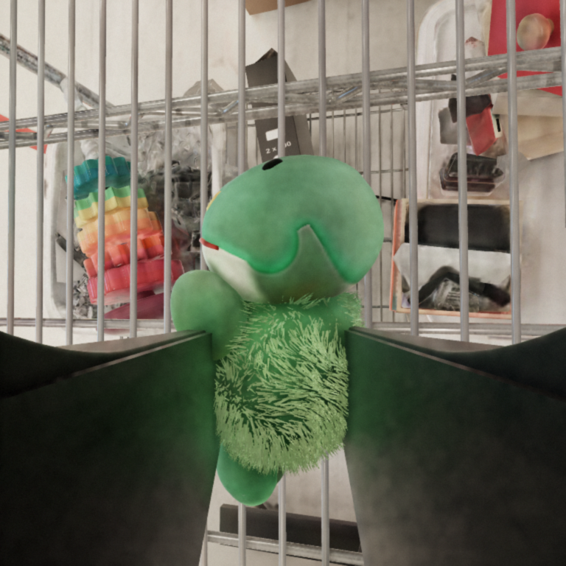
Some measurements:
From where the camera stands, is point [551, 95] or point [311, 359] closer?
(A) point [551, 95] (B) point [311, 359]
B
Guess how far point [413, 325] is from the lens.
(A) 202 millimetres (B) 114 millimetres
A
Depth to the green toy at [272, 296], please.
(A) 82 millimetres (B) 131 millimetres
A
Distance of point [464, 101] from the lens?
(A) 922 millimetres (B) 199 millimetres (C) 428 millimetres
B
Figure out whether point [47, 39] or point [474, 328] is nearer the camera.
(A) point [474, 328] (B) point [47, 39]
A
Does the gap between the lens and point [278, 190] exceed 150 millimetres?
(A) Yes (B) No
B
